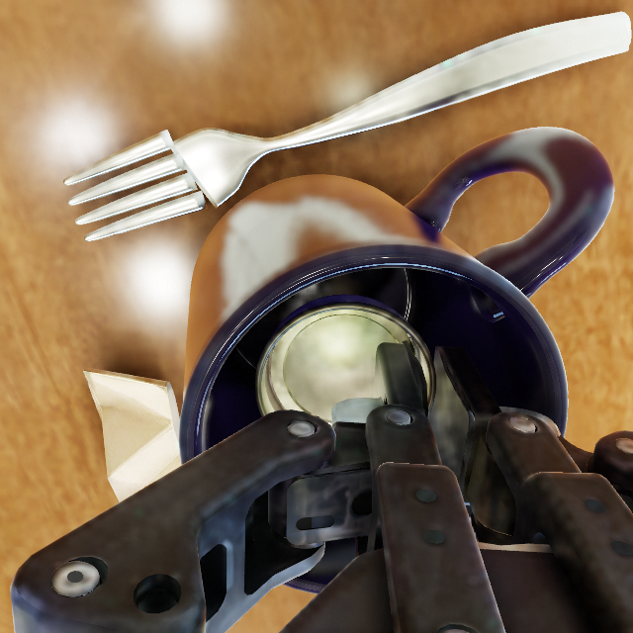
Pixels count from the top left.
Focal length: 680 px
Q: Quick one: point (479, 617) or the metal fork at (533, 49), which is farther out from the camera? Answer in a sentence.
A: As for the metal fork at (533, 49) and point (479, 617), the farther away is the metal fork at (533, 49).
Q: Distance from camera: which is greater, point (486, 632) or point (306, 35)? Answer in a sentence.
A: Of point (486, 632) and point (306, 35), the one farther from the camera is point (306, 35).
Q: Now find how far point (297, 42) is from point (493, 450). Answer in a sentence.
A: A straight line from point (493, 450) to point (297, 42) would be 137 millimetres long.
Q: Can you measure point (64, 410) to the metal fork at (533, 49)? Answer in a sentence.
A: As the crow flies, point (64, 410) to the metal fork at (533, 49) is 190 millimetres.
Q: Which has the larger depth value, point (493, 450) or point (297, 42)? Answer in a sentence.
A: Between point (493, 450) and point (297, 42), the object deeper in the scene is point (297, 42).
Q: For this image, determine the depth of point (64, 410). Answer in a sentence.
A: In camera coordinates, point (64, 410) has a depth of 232 millimetres.
